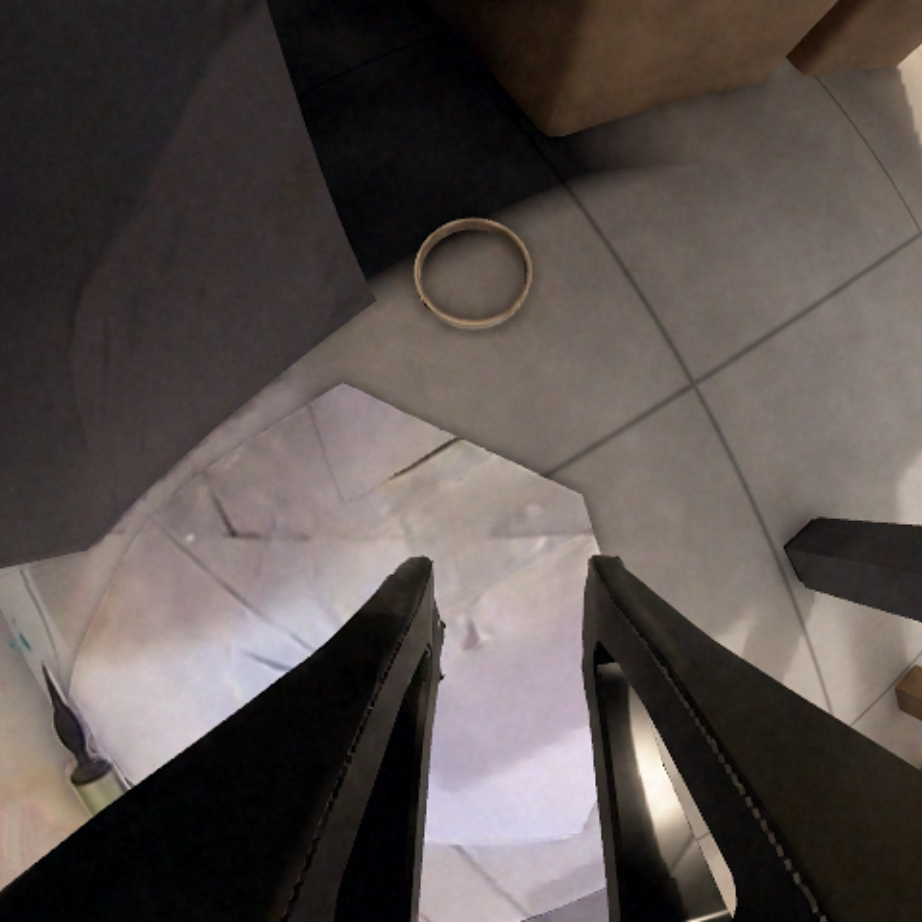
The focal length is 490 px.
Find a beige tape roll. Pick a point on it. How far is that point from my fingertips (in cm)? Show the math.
Where the fingertips would meet: at (510, 586), depth: about 8.1 cm
Beige tape roll: at (506, 233), depth: about 34.4 cm
Ahead = object depth - fingertip depth = 34.4 - 8.1 = 26.3 cm
Right of the fingertips: about 1.0 cm
Down from the fingertips: about -19.2 cm
Total distance = sqrt(ahead^2 + right^2 + down^2) = sqrt(26.3^2 + 1.0^2 + (-19.2)^2) = 32.6 cm
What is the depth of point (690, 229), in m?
0.36
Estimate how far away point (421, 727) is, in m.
0.06
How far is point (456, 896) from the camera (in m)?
0.37
